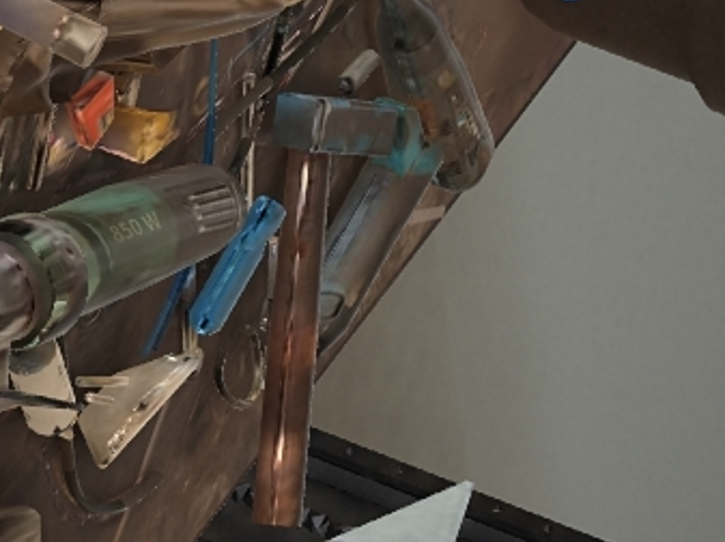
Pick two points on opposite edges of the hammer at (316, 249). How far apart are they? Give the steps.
Actual size ≈ 24.3 cm
Edges: (277, 524), (338, 99)
Size in the image = √((338 - 277)² + (524 - 99)²) = 429 px
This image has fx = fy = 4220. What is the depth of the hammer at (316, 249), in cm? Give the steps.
Distance = focal length · actual size / size in the image = 4220 · 24.3 / 429 = 239.0 cm
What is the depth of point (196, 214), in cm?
223.3
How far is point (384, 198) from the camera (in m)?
2.478
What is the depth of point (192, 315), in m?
2.354
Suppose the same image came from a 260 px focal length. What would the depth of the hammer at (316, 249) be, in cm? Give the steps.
Distance = focal length · actual size / size in the image = 260 · 24.3 / 429 = 14.7 cm
